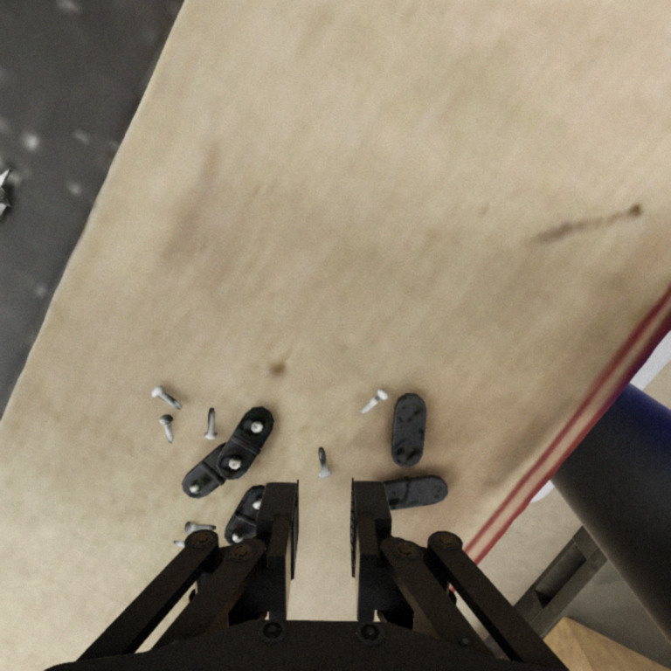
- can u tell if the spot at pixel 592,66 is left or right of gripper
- Relative to the gripper, the spot at pixel 592,66 is on the right.
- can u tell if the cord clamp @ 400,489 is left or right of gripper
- Relative to the gripper, the cord clamp @ 400,489 is on the right.
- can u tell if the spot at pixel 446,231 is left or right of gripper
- Relative to the gripper, the spot at pixel 446,231 is on the right.
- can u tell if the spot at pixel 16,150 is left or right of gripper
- Relative to the gripper, the spot at pixel 16,150 is on the left.
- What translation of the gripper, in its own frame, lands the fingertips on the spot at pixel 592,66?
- Using the gripper's own axes, the move from the fingertips to the spot at pixel 592,66 is 6.8 cm to the right, 11.3 cm up and 1.9 cm forward.
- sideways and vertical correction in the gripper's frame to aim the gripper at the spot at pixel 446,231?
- The sideways and vertical offset from the gripper's axis to the spot at pixel 446,231 is 3.3 cm to the right and 7.2 cm up.
